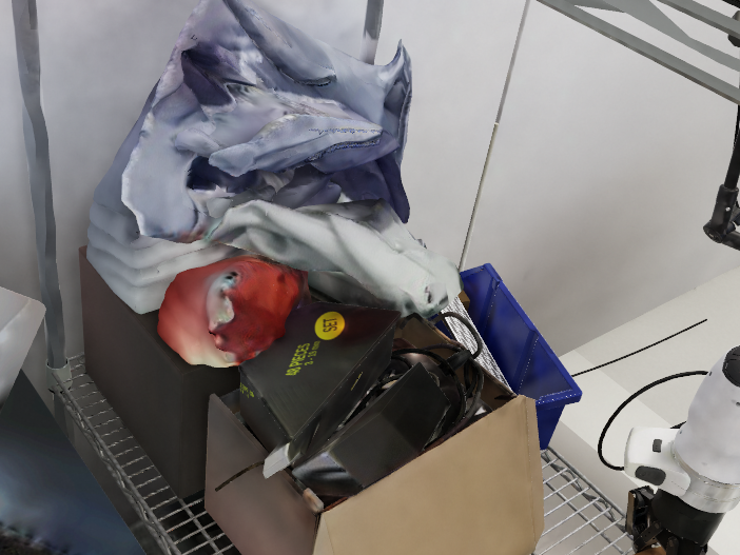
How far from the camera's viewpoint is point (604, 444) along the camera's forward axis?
2393 mm

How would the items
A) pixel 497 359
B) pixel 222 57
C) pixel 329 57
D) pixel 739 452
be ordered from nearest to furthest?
pixel 739 452, pixel 222 57, pixel 329 57, pixel 497 359

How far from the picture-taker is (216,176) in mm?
1105

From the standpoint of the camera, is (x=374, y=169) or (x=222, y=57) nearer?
(x=222, y=57)

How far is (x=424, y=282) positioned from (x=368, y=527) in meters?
0.298

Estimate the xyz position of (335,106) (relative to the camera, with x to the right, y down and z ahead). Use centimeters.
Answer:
(-4.6, -23.0, 126.3)

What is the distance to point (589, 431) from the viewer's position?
242.5cm

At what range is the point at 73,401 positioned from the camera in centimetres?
128.0

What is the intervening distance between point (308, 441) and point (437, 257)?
29.2 centimetres

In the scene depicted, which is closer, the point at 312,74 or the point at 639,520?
the point at 639,520

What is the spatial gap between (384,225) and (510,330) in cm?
33.0

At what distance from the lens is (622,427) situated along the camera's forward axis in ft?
8.052

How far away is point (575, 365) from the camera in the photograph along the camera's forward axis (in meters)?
2.622

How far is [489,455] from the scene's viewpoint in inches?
43.02

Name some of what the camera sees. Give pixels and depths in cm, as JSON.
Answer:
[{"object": "black case", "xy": [306, 411], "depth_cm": 96.9}, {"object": "black power adapter", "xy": [408, 407], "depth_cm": 105.0}, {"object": "pale grey cloth", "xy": [384, 271], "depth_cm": 112.0}]

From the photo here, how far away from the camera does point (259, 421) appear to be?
100.9 cm

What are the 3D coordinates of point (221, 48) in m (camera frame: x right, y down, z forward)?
(-0.178, -0.275, 1.125)

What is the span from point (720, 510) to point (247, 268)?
571mm
